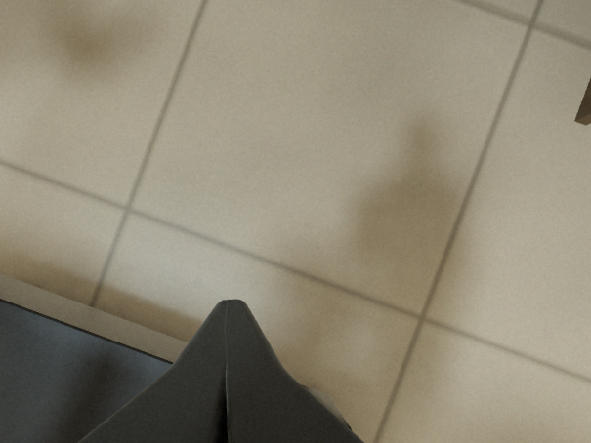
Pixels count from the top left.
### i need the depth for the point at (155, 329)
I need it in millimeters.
About 974 millimeters.

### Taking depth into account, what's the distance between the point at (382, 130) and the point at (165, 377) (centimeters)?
About 95.7 centimeters.

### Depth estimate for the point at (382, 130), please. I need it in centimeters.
About 101.8 centimeters.

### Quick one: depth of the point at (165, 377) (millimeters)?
About 83 millimeters.

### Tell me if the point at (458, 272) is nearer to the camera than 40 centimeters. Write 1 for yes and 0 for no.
0

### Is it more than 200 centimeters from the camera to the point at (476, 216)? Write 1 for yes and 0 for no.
0

